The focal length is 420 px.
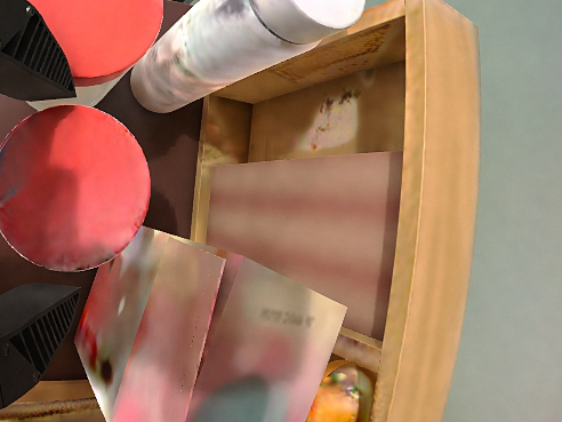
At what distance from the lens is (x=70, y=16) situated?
0.496 ft

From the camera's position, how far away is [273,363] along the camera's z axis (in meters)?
0.136

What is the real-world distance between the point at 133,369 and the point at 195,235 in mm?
156

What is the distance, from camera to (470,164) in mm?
160

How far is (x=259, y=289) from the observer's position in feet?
0.431

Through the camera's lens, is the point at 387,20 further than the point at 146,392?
Yes

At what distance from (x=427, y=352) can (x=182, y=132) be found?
225 mm

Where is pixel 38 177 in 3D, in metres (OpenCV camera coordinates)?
(-0.097, -0.014, 0.149)

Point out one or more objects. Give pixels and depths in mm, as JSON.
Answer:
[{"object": "tall white bottle", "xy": [225, 14], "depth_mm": 153}]

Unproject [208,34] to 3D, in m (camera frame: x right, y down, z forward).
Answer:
(-0.030, -0.076, 0.169)

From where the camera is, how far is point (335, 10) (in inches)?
5.41

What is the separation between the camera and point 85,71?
0.157m

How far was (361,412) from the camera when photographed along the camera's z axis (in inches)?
6.50

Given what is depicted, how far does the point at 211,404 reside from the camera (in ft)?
0.405

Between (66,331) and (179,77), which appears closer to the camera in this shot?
(66,331)

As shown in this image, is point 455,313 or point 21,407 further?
point 21,407

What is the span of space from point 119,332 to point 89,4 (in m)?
0.154

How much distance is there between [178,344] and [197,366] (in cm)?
1.4
